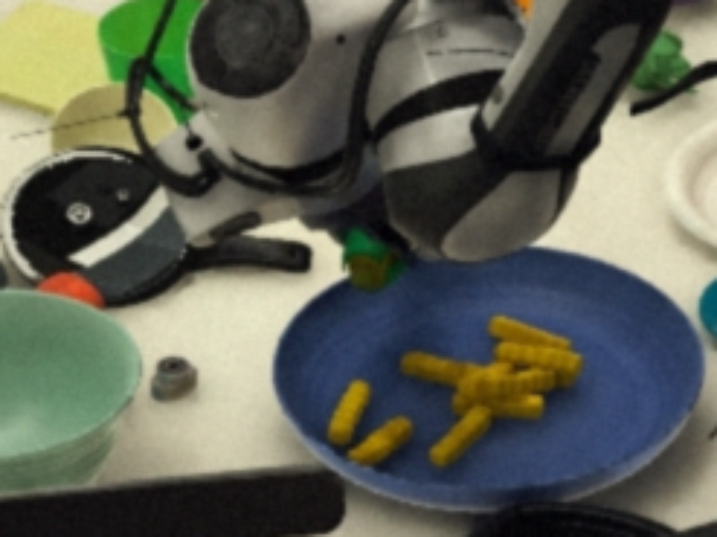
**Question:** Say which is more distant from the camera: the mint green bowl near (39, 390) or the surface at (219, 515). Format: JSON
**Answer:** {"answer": "mint green bowl near (39, 390)"}

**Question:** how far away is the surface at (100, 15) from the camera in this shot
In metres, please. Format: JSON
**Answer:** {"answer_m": 3.92}

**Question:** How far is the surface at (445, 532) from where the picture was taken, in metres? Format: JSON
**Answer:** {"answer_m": 3.44}

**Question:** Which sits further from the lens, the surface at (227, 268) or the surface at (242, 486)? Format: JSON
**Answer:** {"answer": "surface at (227, 268)"}

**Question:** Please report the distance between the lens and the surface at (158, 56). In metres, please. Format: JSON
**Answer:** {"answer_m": 3.80}

